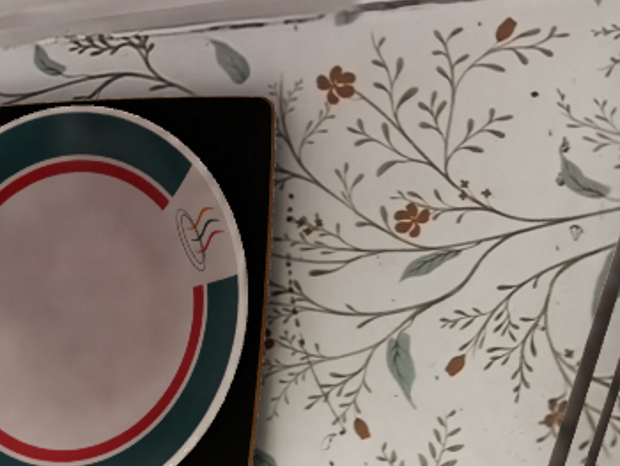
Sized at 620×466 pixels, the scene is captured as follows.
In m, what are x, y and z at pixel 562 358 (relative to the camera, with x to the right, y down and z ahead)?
(0.105, 0.053, 0.392)

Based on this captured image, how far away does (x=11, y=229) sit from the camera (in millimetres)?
470

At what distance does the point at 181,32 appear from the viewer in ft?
1.58

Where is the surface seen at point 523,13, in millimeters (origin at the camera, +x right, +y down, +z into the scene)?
(94, -97, 428)

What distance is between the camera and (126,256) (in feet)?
1.47

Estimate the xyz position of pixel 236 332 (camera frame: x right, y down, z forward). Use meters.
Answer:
(-0.032, 0.044, 0.406)

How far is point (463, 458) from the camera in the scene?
395 millimetres

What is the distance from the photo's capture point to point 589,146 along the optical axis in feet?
1.33

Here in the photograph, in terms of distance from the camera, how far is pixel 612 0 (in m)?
0.42

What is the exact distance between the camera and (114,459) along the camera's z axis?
421 mm

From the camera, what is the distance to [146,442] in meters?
0.42

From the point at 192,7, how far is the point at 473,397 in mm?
240

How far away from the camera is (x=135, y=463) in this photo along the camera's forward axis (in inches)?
16.31
